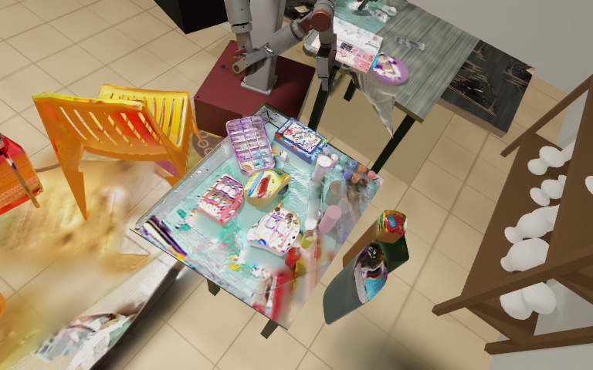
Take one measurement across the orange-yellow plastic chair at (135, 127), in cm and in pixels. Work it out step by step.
True size ~ 60.4 cm
Edges: (58, 158), (190, 106)
Apparent size = sqrt((190 - 58)**2 + (158 - 106)**2) = 142 px
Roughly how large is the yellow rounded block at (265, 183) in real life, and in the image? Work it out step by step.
True size ~ 17.9 cm
Edges: (247, 202), (280, 169)
Apparent size = sqrt((280 - 247)**2 + (202 - 169)**2) = 47 px
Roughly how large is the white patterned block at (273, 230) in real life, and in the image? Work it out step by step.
True size ~ 16.2 cm
Edges: (267, 249), (282, 207)
Apparent size = sqrt((282 - 267)**2 + (249 - 207)**2) = 45 px
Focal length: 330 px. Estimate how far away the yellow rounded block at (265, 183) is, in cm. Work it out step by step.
Depth = focal length * true size / apparent size = 330 * 17.9 / 47 = 125.7 cm
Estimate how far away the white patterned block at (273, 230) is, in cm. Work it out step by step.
Depth = focal length * true size / apparent size = 330 * 16.2 / 45 = 118.8 cm
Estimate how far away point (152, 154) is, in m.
1.518
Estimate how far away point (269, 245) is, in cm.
113.9
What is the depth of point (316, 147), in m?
1.396
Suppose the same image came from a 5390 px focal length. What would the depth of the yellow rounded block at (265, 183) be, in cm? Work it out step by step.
Depth = focal length * true size / apparent size = 5390 * 17.9 / 47 = 2052.8 cm
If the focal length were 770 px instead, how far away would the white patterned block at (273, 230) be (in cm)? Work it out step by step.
Depth = focal length * true size / apparent size = 770 * 16.2 / 45 = 277.2 cm
